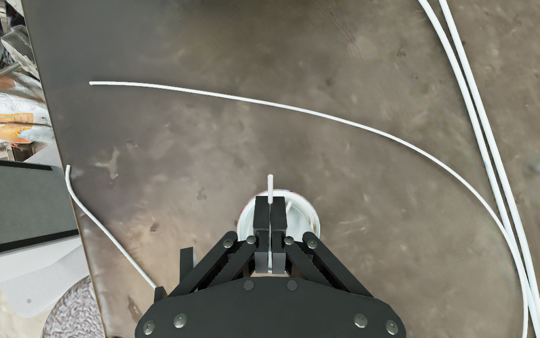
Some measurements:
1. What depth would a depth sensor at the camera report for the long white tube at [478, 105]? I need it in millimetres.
226
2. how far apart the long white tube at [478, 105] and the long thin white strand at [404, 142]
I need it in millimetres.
72
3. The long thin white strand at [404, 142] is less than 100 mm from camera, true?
no
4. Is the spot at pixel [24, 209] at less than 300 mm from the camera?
no
